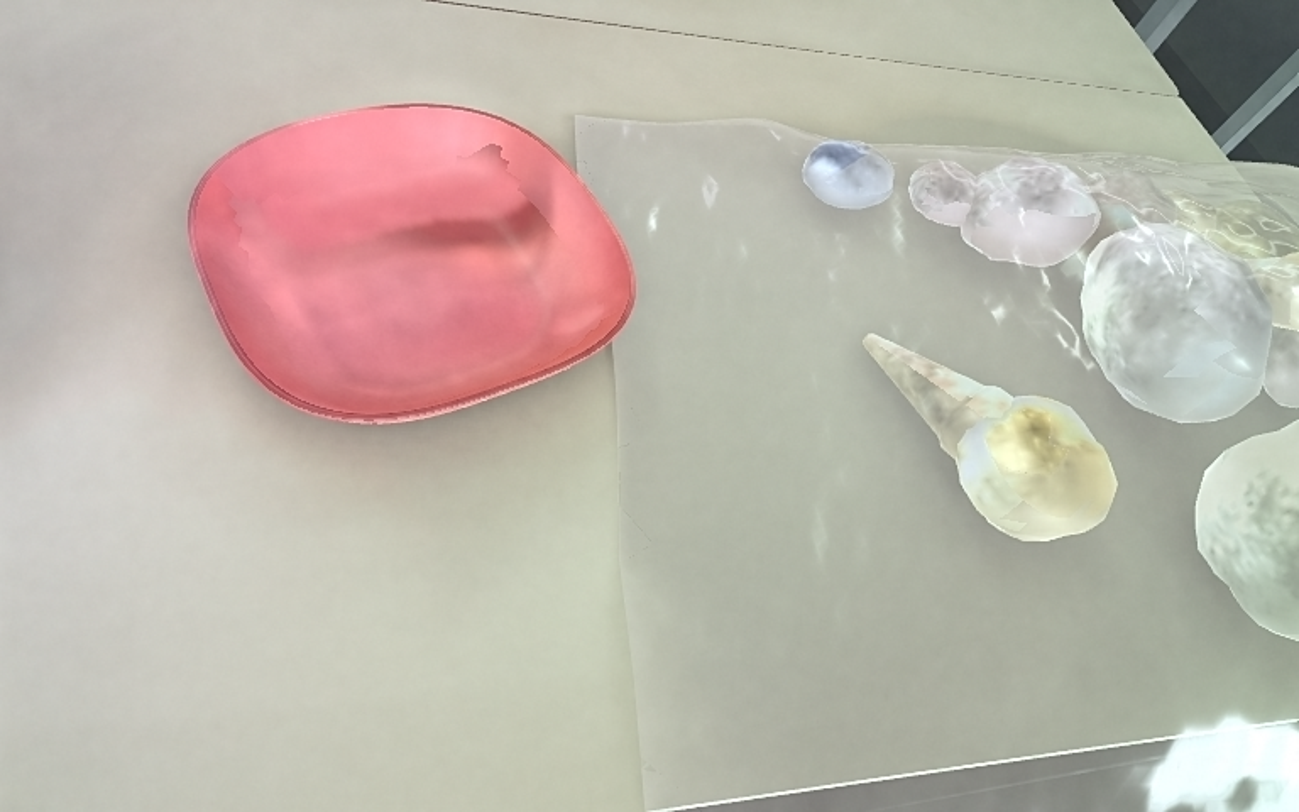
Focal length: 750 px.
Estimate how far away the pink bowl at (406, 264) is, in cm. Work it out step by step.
Real span ≈ 14.4 cm
Opposite edges: (216, 319), (591, 194)
Span in pixels = √((591 − 216)² + (319 − 194)²) = 395 px
Depth = focal length × real span ÷ span in pixels = 750 × 14.4 ÷ 395 = 27.3 cm
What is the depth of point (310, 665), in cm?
21.6
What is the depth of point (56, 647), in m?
0.20
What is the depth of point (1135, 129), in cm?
48.4
